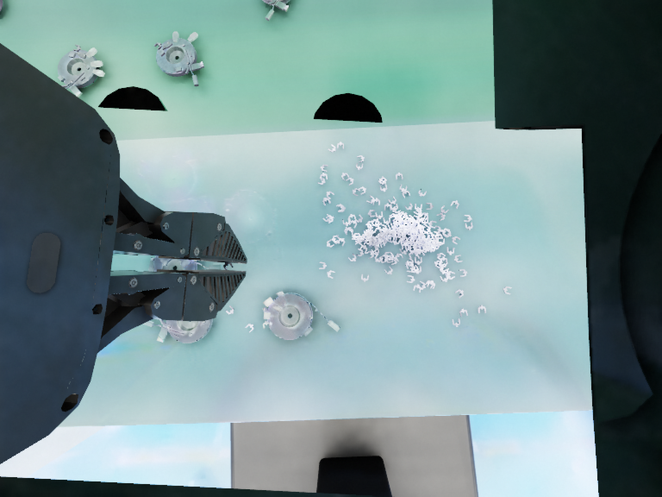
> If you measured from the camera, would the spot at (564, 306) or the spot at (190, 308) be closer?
The spot at (190, 308)
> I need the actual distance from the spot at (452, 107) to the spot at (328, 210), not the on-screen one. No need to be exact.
~0.17 m
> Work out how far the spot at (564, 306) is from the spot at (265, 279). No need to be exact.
~0.28 m
